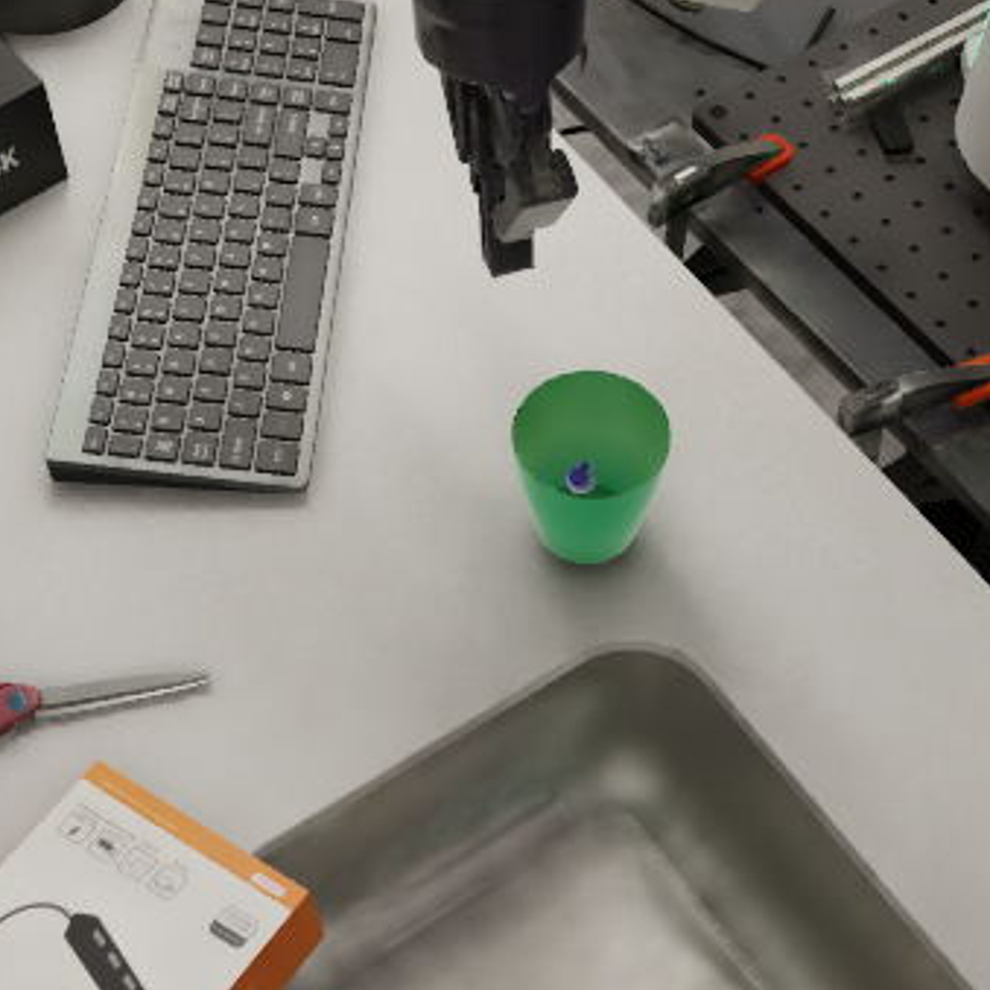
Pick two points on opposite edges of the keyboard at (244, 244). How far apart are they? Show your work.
True size ≈ 13.4 cm
Opposite edges: (99, 223), (340, 258)
Size in the image = √((340 - 99)² + (258 - 223)²) = 244 px
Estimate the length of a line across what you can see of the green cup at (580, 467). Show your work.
True size ≈ 9.6 cm
Opposite edges: (552, 551), (612, 373)
Size in the image = √((612 - 552)² + (551 - 373)²) = 188 px
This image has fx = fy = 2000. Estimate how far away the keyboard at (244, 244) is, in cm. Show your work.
Depth = focal length × true size / size in the image = 2000 × 13.4 / 244 = 109.8 cm
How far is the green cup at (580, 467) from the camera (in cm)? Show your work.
Depth = focal length × true size / size in the image = 2000 × 9.6 / 188 = 102.1 cm
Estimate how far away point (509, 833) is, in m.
1.092
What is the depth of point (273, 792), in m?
0.944
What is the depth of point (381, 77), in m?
1.208
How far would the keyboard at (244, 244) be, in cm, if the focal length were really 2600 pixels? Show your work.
Depth = focal length × true size / size in the image = 2600 × 13.4 / 244 = 142.8 cm
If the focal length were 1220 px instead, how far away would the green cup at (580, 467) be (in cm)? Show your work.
Depth = focal length × true size / size in the image = 1220 × 9.6 / 188 = 62.3 cm
